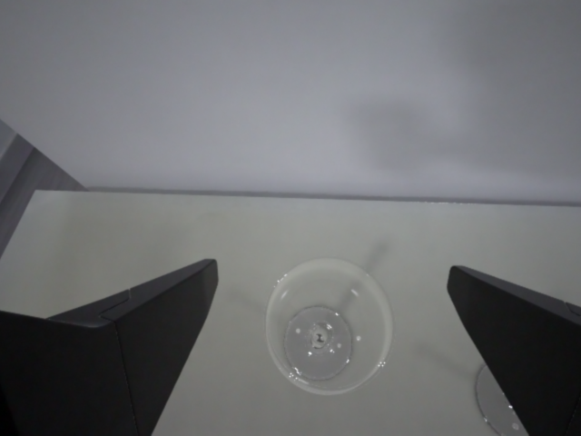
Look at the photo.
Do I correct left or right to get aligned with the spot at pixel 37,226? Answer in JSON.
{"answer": "left"}
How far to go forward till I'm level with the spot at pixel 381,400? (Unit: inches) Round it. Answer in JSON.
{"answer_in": 3}
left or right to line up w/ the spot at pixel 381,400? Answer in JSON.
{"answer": "right"}
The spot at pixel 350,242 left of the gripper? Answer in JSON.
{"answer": false}
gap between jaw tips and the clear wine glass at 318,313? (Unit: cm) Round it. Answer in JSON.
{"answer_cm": 8}
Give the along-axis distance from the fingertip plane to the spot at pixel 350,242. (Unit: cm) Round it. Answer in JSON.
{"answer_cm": 16}
